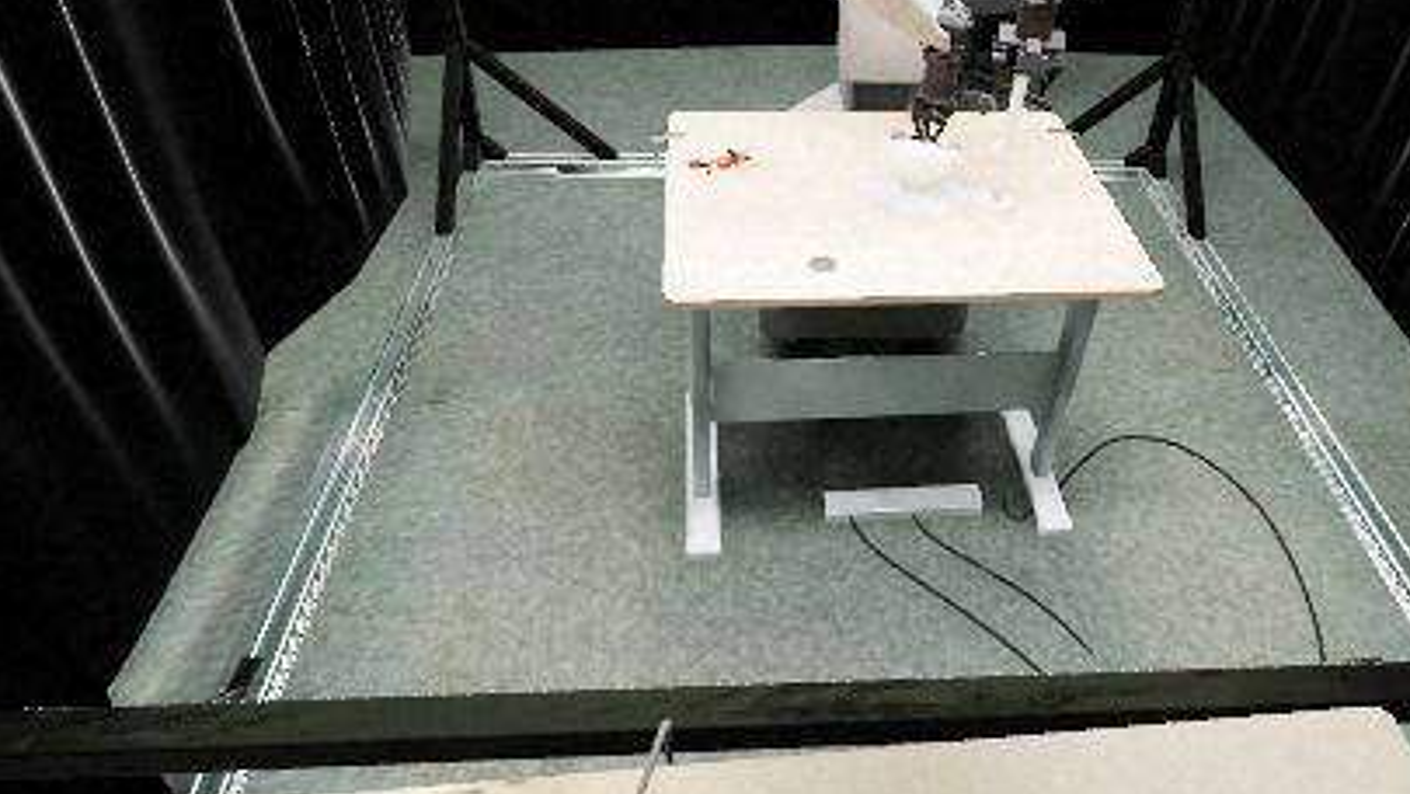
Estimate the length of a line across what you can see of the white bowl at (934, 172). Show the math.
Physical size: about 13.1 cm
Edges: (881, 157), (956, 172)
Size in the image = sqrt((956 - 881)^2 + (172 - 157)^2) = 76 px
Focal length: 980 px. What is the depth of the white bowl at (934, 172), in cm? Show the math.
Depth = focal length * physical size / size in the image = 980 * 13.1 / 76 = 168.9 cm
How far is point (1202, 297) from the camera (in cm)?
260.3
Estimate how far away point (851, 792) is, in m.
0.796
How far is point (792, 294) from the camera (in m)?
1.491
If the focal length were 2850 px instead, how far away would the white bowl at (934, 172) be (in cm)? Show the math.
Depth = focal length * physical size / size in the image = 2850 * 13.1 / 76 = 491.2 cm
